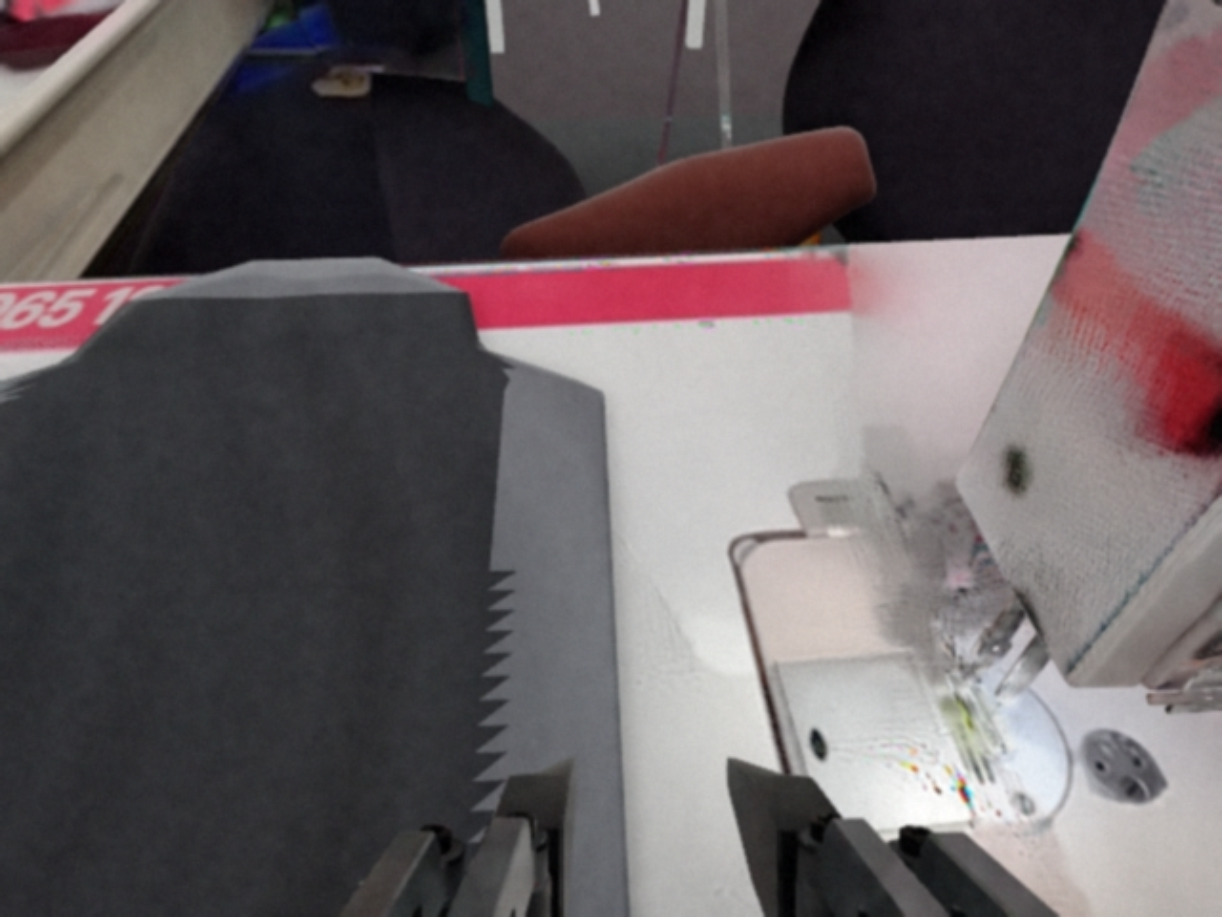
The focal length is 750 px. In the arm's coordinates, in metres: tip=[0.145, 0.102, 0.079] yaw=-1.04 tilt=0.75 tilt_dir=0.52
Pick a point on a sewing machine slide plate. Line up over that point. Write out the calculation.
Sewing machine slide plate: pixel (881, 767)
Where the gripper would land: (640, 865)
Offset right in the picture ~ 0.082 m
Offset up in the picture ~ 0.029 m
Picture right, in the arm's axes = (cos(yaw), sin(yaw)) = (cos(-1.04), sin(-1.04)) = (0.506, -0.862)
Picture up, in the arm's axes = (-sin(yaw), cos(yaw)) = (0.862, 0.506)
Move = offset right * picture right + offset up * picture up = 0.082 * (0.506, -0.862) + 0.029 * (0.862, 0.506) = (0.066, -0.056) m
Goal = tip + move = (0.145, 0.102) + (0.066, -0.056) = (0.211, 0.046) m
Length of the move = sqrt(0.066**2 + (-0.056)**2) = 0.087 m
Lined up already (within 0.02 m)? 0.087 >= 0.02, so no
